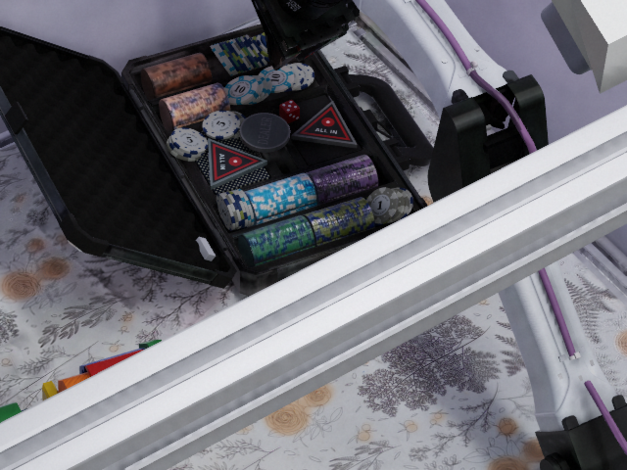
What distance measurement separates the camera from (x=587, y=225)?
121.0 centimetres

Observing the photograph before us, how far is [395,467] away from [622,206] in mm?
1126

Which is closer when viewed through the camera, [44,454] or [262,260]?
[44,454]

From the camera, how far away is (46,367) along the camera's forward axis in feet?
7.83

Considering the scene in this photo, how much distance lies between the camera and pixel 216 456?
2319mm

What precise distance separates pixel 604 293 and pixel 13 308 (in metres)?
0.60

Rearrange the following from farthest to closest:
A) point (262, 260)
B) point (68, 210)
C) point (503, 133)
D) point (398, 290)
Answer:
point (262, 260) > point (68, 210) > point (503, 133) > point (398, 290)

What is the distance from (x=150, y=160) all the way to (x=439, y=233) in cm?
134.5

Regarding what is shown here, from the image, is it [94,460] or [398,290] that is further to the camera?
[398,290]

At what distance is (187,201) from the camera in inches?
97.62

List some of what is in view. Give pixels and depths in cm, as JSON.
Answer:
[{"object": "red die", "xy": [285, 110], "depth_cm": 256.2}, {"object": "dealer button", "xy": [270, 131], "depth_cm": 254.1}]

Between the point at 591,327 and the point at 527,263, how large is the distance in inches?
49.96

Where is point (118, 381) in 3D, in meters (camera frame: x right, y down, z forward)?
(-0.088, 0.066, 1.098)

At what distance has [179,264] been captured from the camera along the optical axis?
7.709ft

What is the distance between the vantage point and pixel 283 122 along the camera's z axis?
8.369ft

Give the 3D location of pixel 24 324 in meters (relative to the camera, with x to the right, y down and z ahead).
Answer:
(-0.288, 0.089, 2.422)

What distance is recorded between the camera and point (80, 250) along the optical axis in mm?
2274

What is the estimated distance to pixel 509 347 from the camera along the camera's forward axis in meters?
2.43
